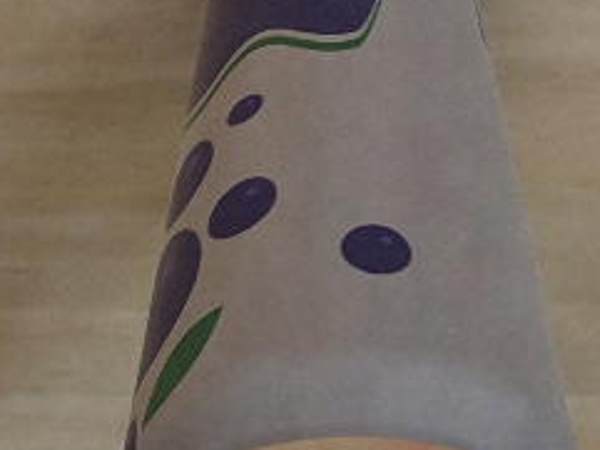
1. Less than 60 mm from the camera: is that where point (374, 267) is? Answer yes or no.
no
2. what depth is point (58, 282) at
Answer in mm.
277 mm
3. camera to the can at (367, 379) distance pls
Answer in mm.
106 mm
4. does point (130, 436) sit closer to the lens than point (543, 133) does
Answer yes or no.
yes
5. Which is more close to camera, point (501, 399) or point (397, 95)?
point (501, 399)
